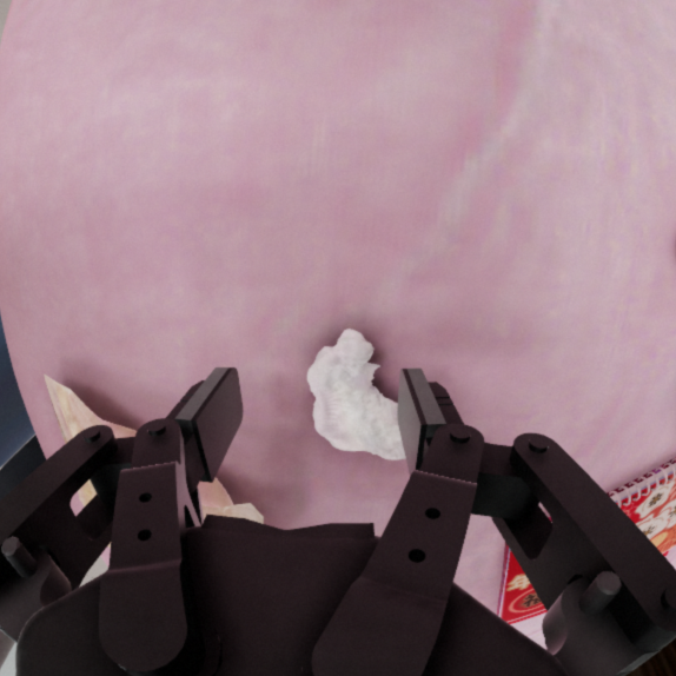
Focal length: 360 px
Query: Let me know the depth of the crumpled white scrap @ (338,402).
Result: 13.6 cm
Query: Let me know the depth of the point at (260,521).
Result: 13.8 cm
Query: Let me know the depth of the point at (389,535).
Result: 4.7 cm
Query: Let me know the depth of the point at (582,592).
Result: 4.0 cm
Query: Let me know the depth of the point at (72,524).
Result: 5.8 cm
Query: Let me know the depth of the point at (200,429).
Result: 8.9 cm
